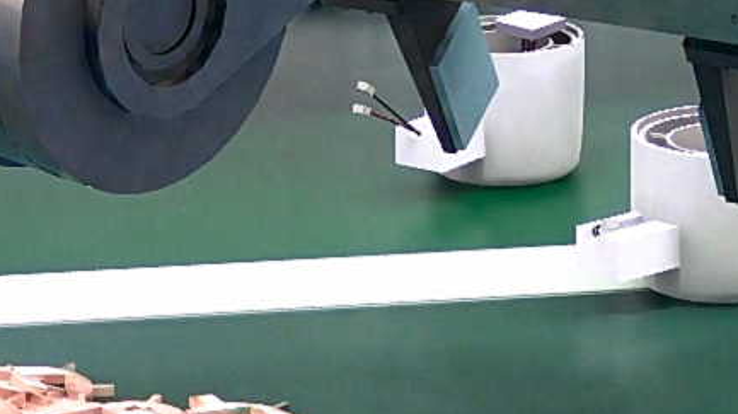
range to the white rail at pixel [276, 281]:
118.6 cm
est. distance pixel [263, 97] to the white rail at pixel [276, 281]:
26.7 cm
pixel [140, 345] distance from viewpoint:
112.7 cm
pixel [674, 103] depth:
142.3 cm
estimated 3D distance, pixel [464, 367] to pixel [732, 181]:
13.4 cm
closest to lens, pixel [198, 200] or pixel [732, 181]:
pixel [732, 181]
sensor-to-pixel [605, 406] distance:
106.4 cm
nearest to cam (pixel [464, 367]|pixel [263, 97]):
pixel [464, 367]
